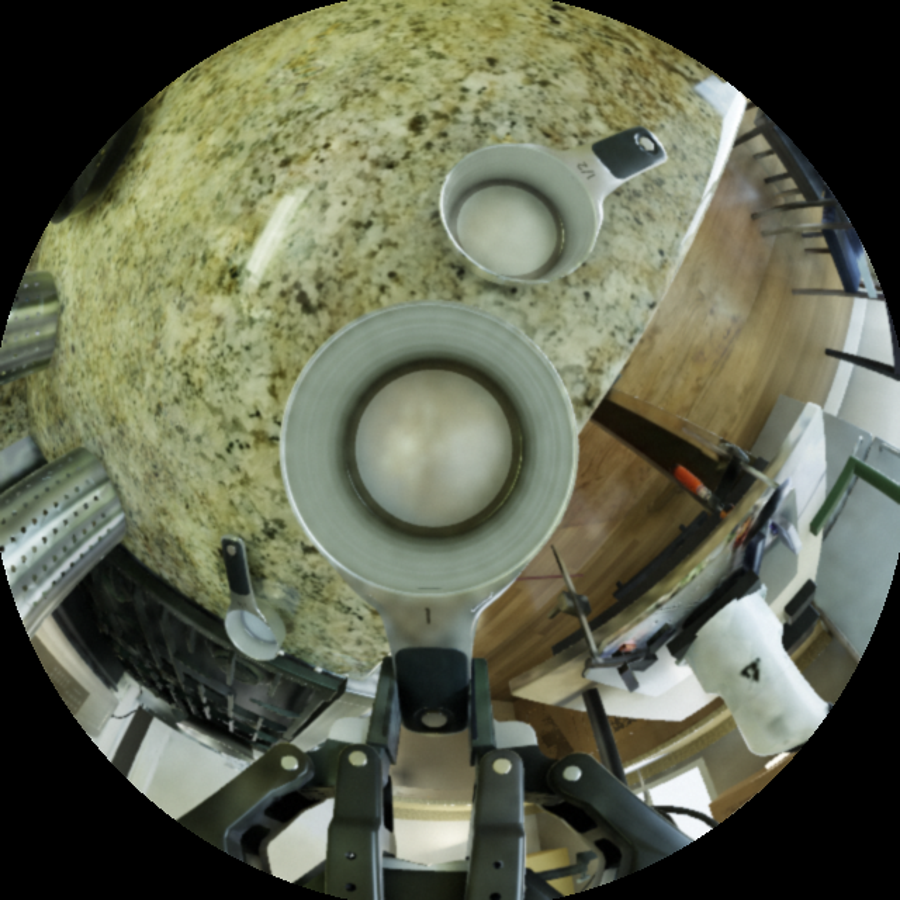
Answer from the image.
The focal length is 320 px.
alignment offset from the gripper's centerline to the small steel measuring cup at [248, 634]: 196 mm to the left, 133 mm down
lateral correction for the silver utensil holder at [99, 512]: left
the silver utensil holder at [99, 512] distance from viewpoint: 165 mm
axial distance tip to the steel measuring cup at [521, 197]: 88 mm
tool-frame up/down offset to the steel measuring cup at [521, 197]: 205 mm up
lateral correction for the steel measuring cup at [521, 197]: 44 mm to the right
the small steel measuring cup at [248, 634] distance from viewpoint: 235 mm
